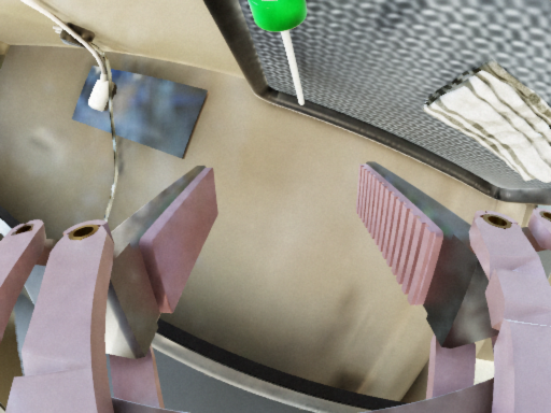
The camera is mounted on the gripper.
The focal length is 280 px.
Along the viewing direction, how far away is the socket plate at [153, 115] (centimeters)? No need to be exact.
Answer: 34
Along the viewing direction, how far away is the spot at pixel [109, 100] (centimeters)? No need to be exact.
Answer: 31
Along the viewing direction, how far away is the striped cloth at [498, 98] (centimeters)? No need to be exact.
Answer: 12
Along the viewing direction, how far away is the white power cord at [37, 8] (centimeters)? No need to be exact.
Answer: 17
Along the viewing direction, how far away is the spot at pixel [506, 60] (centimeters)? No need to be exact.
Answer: 9
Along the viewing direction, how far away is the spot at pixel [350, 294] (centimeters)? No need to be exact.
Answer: 33
